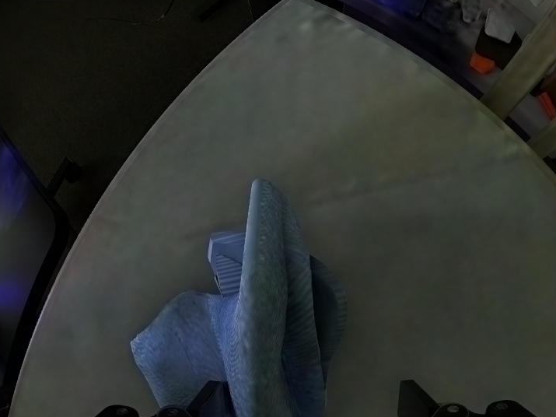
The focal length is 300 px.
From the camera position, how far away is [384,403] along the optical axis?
0.469ft

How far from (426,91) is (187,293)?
0.194 m

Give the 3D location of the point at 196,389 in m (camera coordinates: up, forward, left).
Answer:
(-0.092, 0.134, 0.045)

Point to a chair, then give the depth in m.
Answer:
(551, 33), 0.138 m

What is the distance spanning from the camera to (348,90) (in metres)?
0.183

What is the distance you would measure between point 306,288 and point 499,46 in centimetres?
77.7

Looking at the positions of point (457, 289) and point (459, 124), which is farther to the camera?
point (459, 124)

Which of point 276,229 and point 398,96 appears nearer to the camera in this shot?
point 276,229

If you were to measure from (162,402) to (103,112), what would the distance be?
4.181ft

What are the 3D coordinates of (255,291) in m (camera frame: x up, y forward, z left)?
(-0.022, 0.079, 0.006)

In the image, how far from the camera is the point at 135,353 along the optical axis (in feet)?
0.473

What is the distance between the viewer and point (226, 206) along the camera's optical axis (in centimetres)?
17.4

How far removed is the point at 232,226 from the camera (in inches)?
6.73

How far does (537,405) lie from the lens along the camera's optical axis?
127 millimetres

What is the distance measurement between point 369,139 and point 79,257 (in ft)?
0.673

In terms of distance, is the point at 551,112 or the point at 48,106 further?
the point at 48,106

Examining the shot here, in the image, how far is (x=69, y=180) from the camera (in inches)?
38.94

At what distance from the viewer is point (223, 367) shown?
12.5 cm
